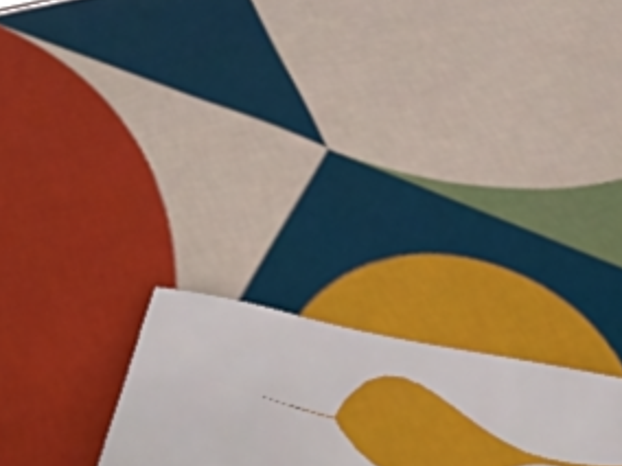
I want to know how far point 217,410 is from the camera.
Answer:
About 34.8 cm.
dist point 329,285 to point 246,370?
Answer:
About 4.9 cm.
Which sits in front relative to the camera, point 366,401 or point 198,154?
Answer:
Point 366,401.
Along the viewing direction, how far away is point 246,370?
Answer:
About 35.9 cm.
Tell me the distance from the viewpoint to point 351,394.
Answer:
About 36.5 cm.
Find the distance between point 329,285 and the camera.
Answer:
About 38.9 cm.
What is the distance between the camera and point 58,327?
Answer:
About 37.0 cm.
What's the length of the vector from point 366,401 to point 351,394?
Answer:
About 0.5 cm.
